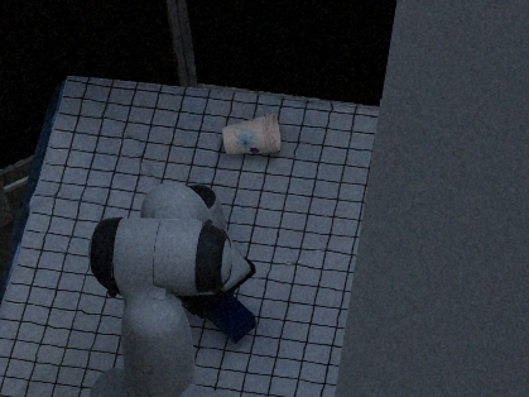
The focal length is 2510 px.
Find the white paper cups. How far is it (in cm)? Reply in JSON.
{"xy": [232, 142], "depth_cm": 466.2}
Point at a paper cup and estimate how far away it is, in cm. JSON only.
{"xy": [275, 134], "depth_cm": 470.8}
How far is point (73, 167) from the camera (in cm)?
472.1
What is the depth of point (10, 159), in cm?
537.3
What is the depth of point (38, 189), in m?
4.700
